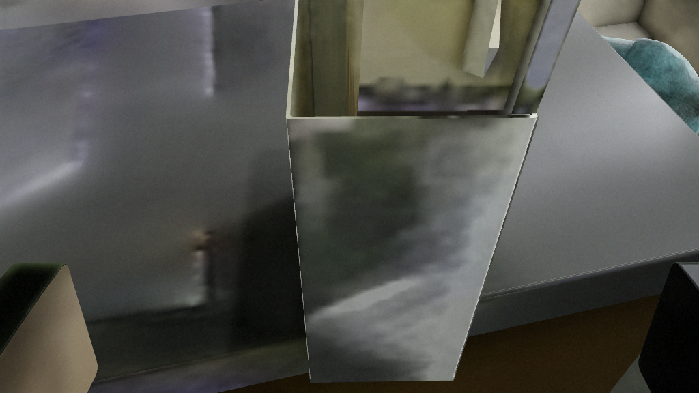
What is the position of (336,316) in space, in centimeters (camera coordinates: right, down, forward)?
(-0.5, 4.3, 21.0)

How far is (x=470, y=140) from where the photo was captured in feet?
0.49

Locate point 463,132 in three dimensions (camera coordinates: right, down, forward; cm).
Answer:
(2.9, -1.6, 14.6)

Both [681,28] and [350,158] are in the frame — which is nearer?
[350,158]

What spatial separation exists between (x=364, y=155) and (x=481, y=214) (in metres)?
0.04

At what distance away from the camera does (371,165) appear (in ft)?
0.51

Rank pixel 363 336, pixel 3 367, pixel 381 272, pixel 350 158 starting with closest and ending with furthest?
pixel 3 367 → pixel 350 158 → pixel 381 272 → pixel 363 336

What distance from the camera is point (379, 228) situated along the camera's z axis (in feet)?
0.57

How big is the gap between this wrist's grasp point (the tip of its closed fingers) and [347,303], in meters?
0.11

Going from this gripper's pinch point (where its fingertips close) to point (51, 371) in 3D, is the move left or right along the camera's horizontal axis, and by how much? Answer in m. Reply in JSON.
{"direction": "left", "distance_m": 0.043}

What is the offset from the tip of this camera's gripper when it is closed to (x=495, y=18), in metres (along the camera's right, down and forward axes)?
(0.025, -0.046, 0.011)

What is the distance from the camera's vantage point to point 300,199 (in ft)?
0.54

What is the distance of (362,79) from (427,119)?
2.0cm

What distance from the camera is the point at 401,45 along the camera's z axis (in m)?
0.13

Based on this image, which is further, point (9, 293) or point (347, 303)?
point (347, 303)

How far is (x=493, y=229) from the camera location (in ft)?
0.57

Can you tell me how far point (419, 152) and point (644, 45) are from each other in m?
0.56

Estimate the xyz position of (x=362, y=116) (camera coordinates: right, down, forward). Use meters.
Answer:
(0.003, -0.020, 0.143)

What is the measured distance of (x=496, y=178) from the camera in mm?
159

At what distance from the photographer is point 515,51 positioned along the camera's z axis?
0.425ft

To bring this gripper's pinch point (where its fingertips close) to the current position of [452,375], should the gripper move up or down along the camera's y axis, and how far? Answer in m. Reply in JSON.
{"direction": "down", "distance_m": 0.064}

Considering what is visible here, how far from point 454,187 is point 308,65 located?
0.10 meters

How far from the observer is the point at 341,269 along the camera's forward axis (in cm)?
18.9

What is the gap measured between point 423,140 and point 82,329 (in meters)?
0.09

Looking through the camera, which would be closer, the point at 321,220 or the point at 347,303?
the point at 321,220

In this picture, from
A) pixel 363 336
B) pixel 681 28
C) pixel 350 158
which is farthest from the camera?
pixel 681 28

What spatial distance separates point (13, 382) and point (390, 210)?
4.43 inches
